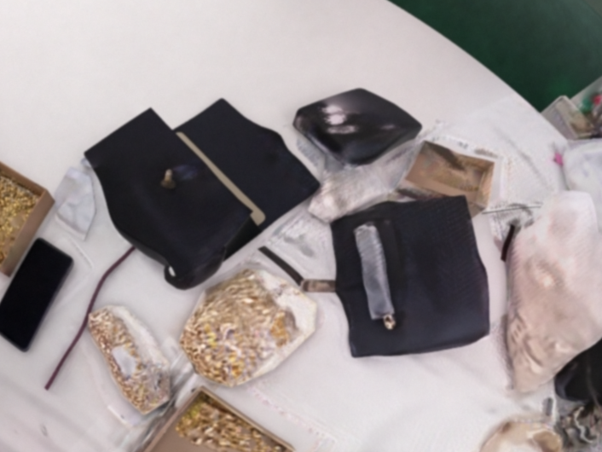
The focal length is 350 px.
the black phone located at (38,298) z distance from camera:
394 mm
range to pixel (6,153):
463 mm
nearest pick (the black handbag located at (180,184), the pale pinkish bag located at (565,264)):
The black handbag
